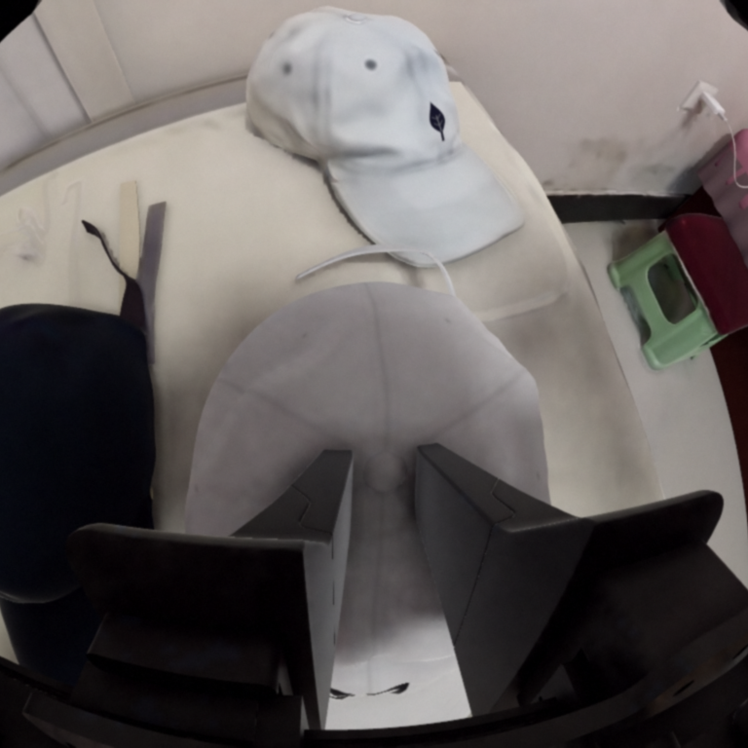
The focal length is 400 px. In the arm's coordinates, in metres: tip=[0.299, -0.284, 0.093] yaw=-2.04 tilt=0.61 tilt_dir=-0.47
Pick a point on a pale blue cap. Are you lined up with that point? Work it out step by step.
Pale blue cap: pixel (371, 126)
Going straight down, the gripper lands at: (352, 469)
Error right in the image ~ 0.015 m
Error up in the image ~ 0.226 m
Image right, in the arm's axes = (cos(yaw), sin(yaw)) = (cos(-2.04), sin(-2.04)) = (-0.452, -0.892)
Image up, in the arm's axes = (-sin(yaw), cos(yaw)) = (0.892, -0.452)
Move = error right * image right + error up * image up = 0.015 * (-0.452, -0.892) + 0.226 * (0.892, -0.452) = (0.195, -0.116) m
New position = tip + move = (0.299, -0.284) + (0.195, -0.116) = (0.494, -0.400) m
Length of the move = sqrt(0.195**2 + (-0.116)**2) = 0.227 m
Lined up (within 0.02 m)? 0.227 >= 0.02, so no
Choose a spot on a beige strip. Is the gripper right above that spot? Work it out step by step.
Beige strip: pixel (130, 231)
Going straight down, the gripper lands at: (352, 469)
Error right in the image ~ -0.192 m
Error up in the image ~ 0.195 m
Image right, in the arm's axes = (cos(yaw), sin(yaw)) = (cos(-2.04), sin(-2.04)) = (-0.452, -0.892)
Image up, in the arm's axes = (-sin(yaw), cos(yaw)) = (0.892, -0.452)
Move = error right * image right + error up * image up = -0.192 * (-0.452, -0.892) + 0.195 * (0.892, -0.452) = (0.261, 0.083) m
New position = tip + move = (0.299, -0.284) + (0.261, 0.083) = (0.560, -0.201) m
Length of the move = sqrt(0.261**2 + 0.083**2) = 0.274 m
Lined up (within 0.02 m)? 0.274 >= 0.02, so no
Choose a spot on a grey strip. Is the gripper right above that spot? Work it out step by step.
Grey strip: pixel (151, 240)
Going straight down, the gripper lands at: (352, 469)
Error right in the image ~ -0.166 m
Error up in the image ~ 0.182 m
Image right, in the arm's axes = (cos(yaw), sin(yaw)) = (cos(-2.04), sin(-2.04)) = (-0.452, -0.892)
Image up, in the arm's axes = (-sin(yaw), cos(yaw)) = (0.892, -0.452)
Move = error right * image right + error up * image up = -0.166 * (-0.452, -0.892) + 0.182 * (0.892, -0.452) = (0.237, 0.066) m
New position = tip + move = (0.299, -0.284) + (0.237, 0.066) = (0.536, -0.218) m
Length of the move = sqrt(0.237**2 + 0.066**2) = 0.246 m
Lined up (within 0.02 m)? 0.246 >= 0.02, so no
